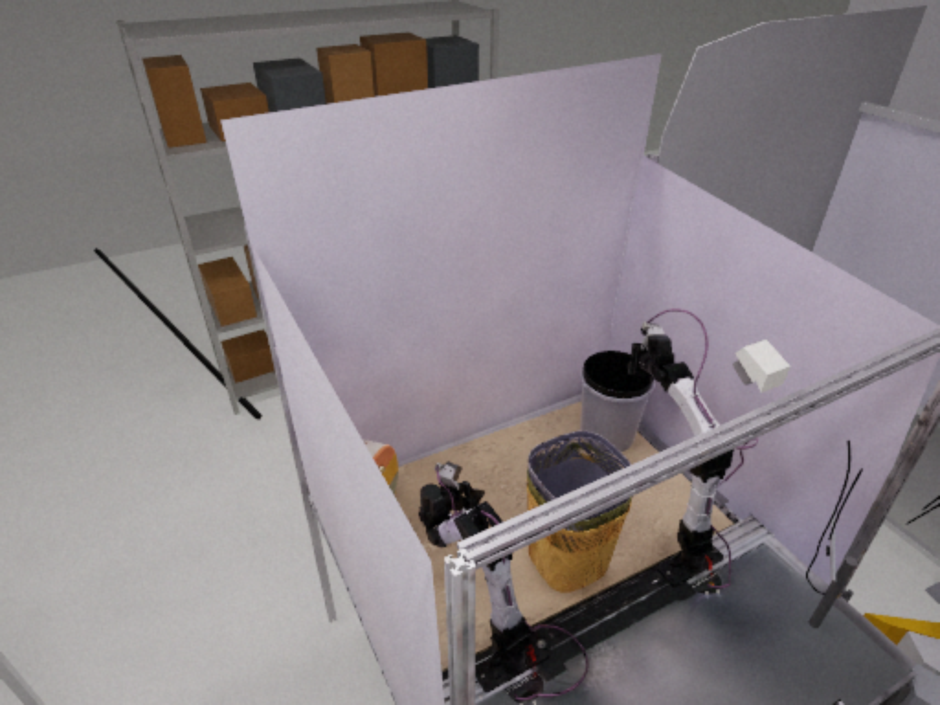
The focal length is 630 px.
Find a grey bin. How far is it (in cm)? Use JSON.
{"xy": [615, 417], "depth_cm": 208.7}
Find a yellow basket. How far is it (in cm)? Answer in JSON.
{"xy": [559, 562], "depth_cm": 167.7}
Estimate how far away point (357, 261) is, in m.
1.689
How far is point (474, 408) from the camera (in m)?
2.224
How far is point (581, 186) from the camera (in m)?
1.913
